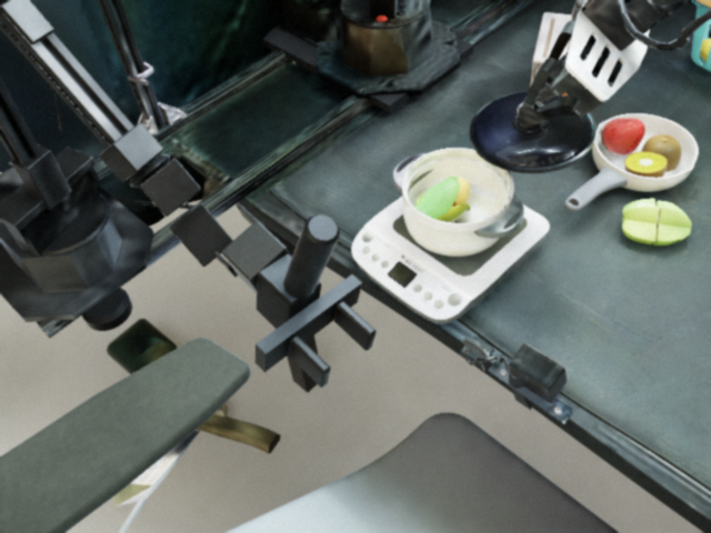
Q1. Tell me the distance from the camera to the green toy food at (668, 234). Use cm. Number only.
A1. 73

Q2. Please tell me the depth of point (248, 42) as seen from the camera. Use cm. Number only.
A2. 99

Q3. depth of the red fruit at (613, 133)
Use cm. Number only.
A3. 81

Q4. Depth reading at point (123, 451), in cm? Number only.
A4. 68

